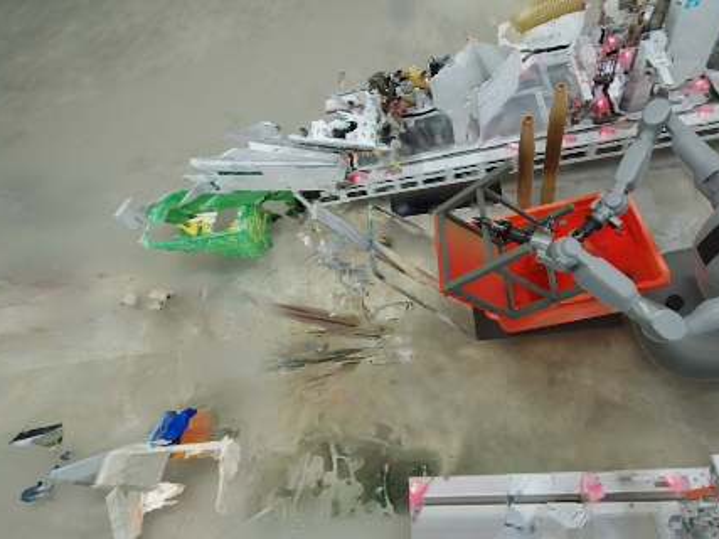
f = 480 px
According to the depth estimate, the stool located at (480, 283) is 1.78 m from the camera.
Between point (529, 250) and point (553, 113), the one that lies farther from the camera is point (553, 113).
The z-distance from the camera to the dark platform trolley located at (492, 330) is 2.23 m.
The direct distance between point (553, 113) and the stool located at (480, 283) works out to 0.82 m.
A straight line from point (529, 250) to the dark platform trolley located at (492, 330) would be 0.91 m long.
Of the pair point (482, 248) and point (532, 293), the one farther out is point (532, 293).
